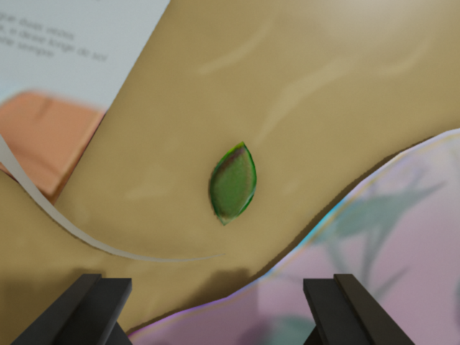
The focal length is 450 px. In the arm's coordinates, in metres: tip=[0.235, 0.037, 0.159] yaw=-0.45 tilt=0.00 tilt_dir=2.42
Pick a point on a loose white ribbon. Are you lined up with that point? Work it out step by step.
Loose white ribbon: at (16, 170)
Spot straight below the gripper: (222, 236)
Error right in the image ≈ -0.071 m
Error up in the image ≈ 0.029 m
Image right, in the arm's axes = (cos(yaw), sin(yaw)) = (cos(-0.45), sin(-0.45)) = (0.900, -0.435)
Image up, in the arm's axes = (-sin(yaw), cos(yaw)) = (0.435, 0.900)
Move = error right · image right + error up · image up = -0.071 · (0.900, -0.435) + 0.029 · (0.435, 0.900) = (-0.051, 0.057) m
New position = tip + move = (0.235, 0.037) + (-0.051, 0.057) = (0.184, 0.094) m
Length of the move = √((-0.051)² + 0.057²) = 0.076 m
Lined up (within 0.02 m)? 0.076 ≥ 0.02, so no
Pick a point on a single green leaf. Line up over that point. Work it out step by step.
Single green leaf: at (225, 192)
Spot straight below the gripper: (222, 236)
Error right in the image ≈ 0.001 m
Error up in the image ≈ 0.018 m
Image right, in the arm's axes = (cos(yaw), sin(yaw)) = (cos(-0.45), sin(-0.45)) = (0.900, -0.435)
Image up, in the arm's axes = (-sin(yaw), cos(yaw)) = (0.435, 0.900)
Move = error right · image right + error up · image up = 0.001 · (0.900, -0.435) + 0.018 · (0.435, 0.900) = (0.009, 0.016) m
New position = tip + move = (0.235, 0.037) + (0.009, 0.016) = (0.244, 0.053) m
Length of the move = √(0.009² + 0.016²) = 0.018 m
Lined up to begin with (within 0.02 m)? 0.018 < 0.02, so yes
